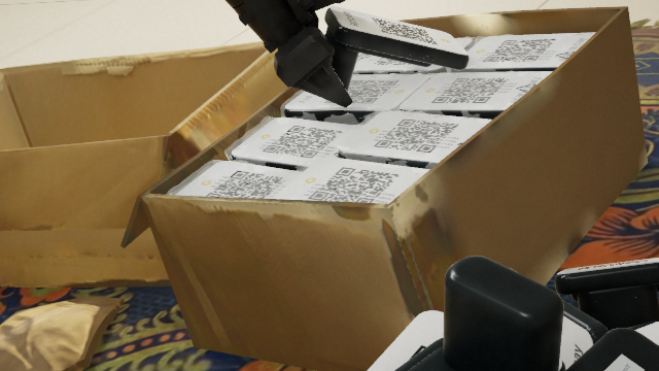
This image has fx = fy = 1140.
In this picture, how far from the camera is the surface at x=257, y=243? Use meters. No need to be exact. Answer in JSON.
Answer: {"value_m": 1.1}
between the surface at x=29, y=99 and the surface at x=547, y=140 which is further from camera
Answer in JSON.
Answer: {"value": "surface at x=29, y=99"}
Guess how far the surface at x=595, y=99 is from the lens. Use meters. No need to be exact. Answer in JSON.
Answer: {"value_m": 1.2}
Estimate depth: the surface at x=594, y=131. Use meters. No need to be exact. Answer in JSON.
Answer: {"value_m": 1.2}
